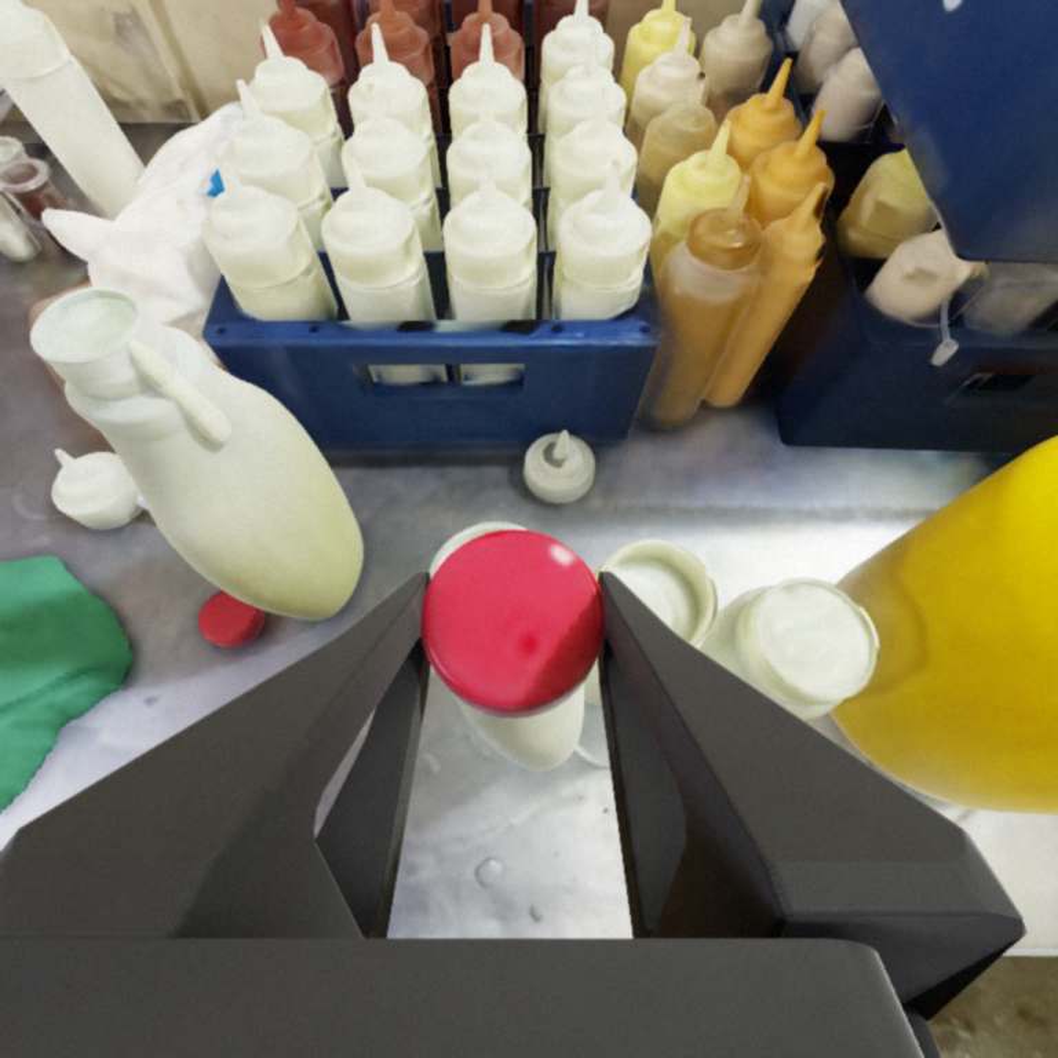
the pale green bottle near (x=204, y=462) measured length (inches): 8.1
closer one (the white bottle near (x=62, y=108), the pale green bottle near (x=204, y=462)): pale green bottle
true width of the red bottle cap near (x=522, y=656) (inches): 1.5
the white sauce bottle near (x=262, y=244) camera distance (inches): 11.2
